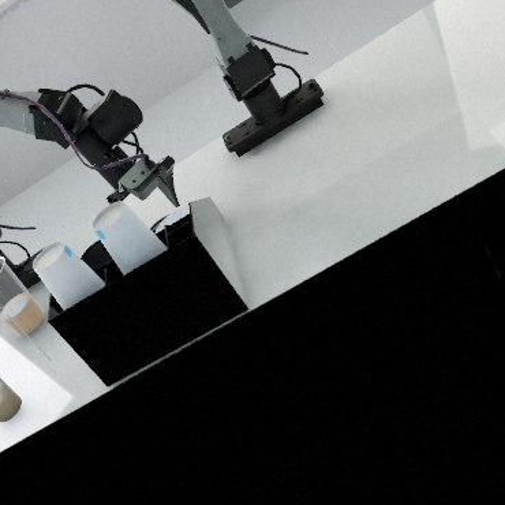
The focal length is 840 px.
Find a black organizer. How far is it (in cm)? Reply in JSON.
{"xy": [186, 309], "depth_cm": 122.9}
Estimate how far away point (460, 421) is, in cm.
139.0
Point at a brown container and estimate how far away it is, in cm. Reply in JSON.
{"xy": [2, 397], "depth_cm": 138.6}
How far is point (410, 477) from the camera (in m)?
1.459
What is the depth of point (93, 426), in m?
1.337
